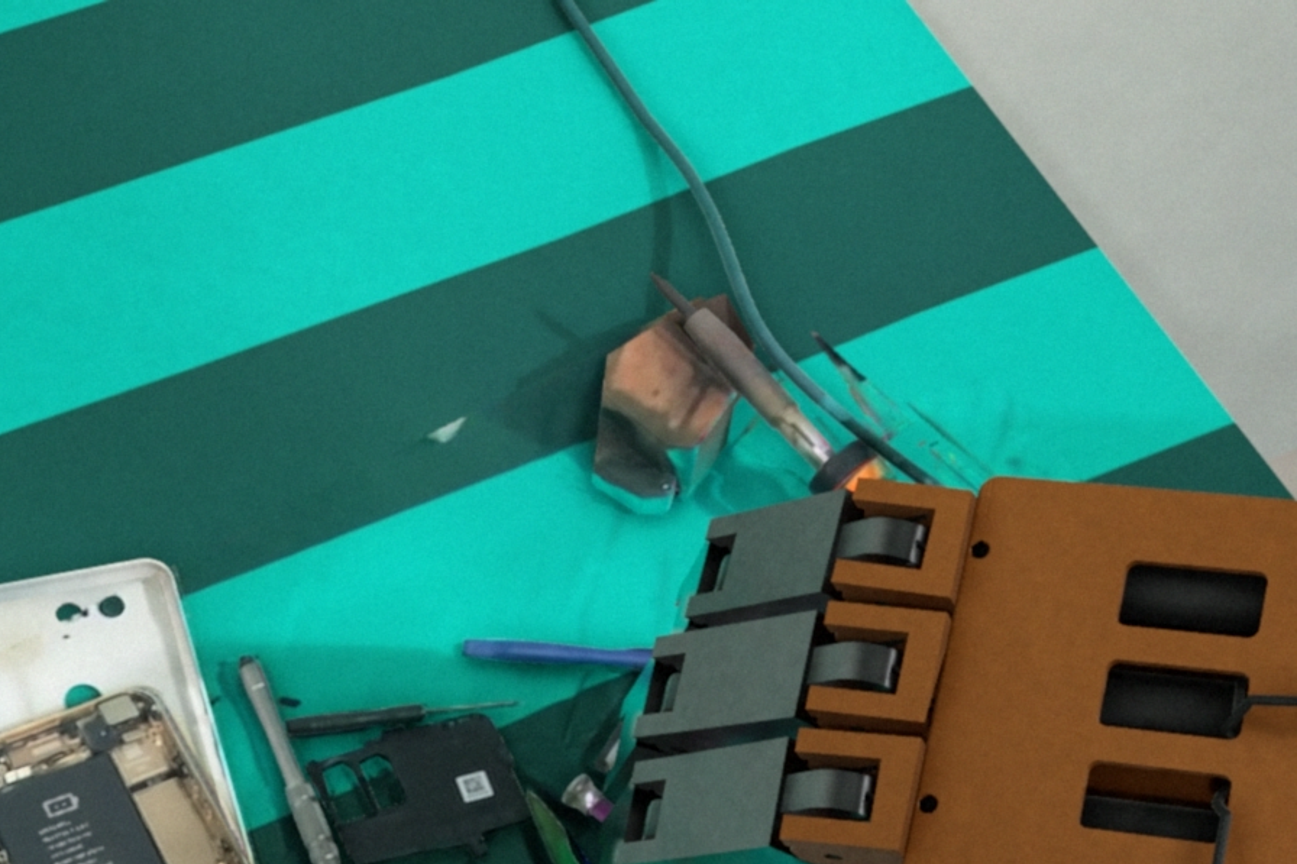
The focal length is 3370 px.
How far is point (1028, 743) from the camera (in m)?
0.878
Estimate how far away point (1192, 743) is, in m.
0.862
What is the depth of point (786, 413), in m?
1.143
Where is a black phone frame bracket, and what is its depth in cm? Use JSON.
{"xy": [481, 785], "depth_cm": 108.9}
